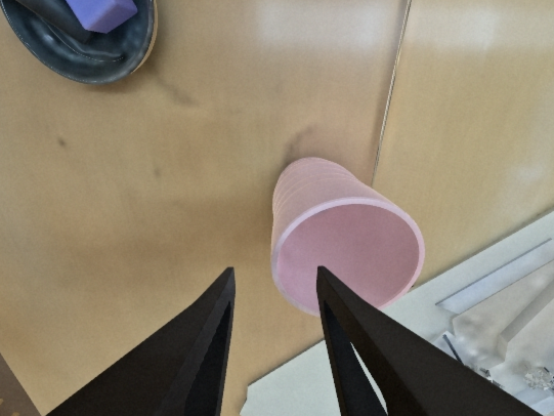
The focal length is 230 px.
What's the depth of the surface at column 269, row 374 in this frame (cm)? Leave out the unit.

34.0

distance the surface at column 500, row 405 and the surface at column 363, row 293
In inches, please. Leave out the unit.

4.2

